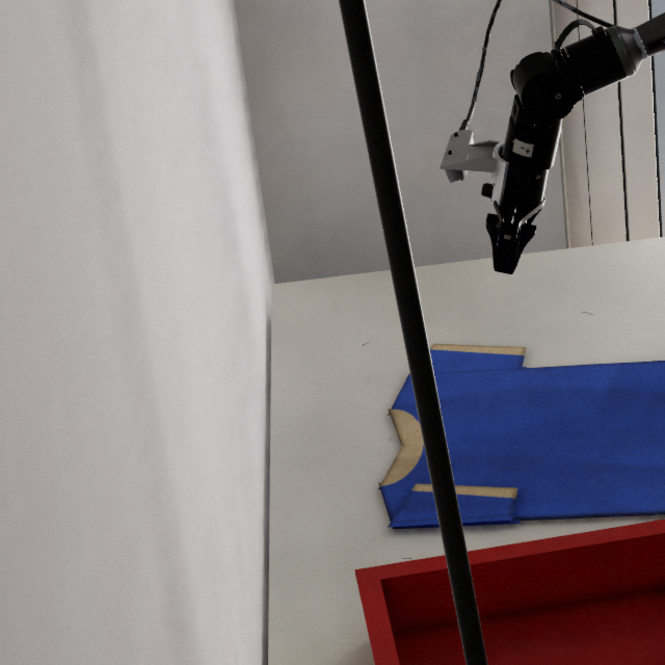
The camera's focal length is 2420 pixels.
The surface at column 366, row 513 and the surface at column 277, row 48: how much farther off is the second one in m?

0.42 m

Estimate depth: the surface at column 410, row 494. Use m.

2.53 m

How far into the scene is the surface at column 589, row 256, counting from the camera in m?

2.92 m

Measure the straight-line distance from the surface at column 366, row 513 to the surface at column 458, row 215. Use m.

0.66 m

